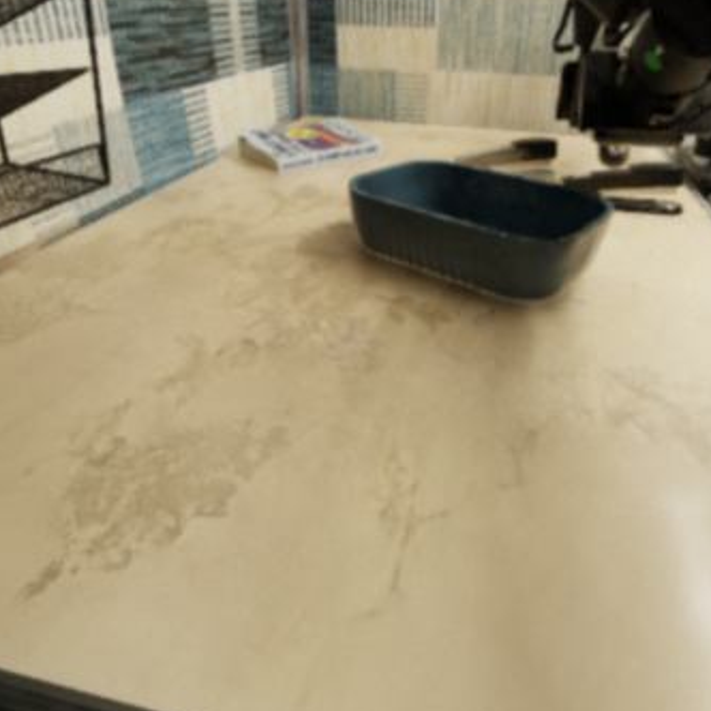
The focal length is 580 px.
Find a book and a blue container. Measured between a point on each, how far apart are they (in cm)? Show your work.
Book: pixel (288, 142), depth ≈ 90.3 cm
Blue container: pixel (510, 238), depth ≈ 46.5 cm
Offset across the image ≈ 31.3 cm
Depth offset = 90.3 - 46.5 = 43.8 cm
Straight-line distance = sqrt(offset across the image^2 + depth offset^2) = sqrt(31.3^2 + 43.8^2) = 53.8 cm
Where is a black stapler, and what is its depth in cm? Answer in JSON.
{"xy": [664, 174], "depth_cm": 71.0}
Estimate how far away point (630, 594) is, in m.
0.263
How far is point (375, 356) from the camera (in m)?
0.427
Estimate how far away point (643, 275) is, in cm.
56.5
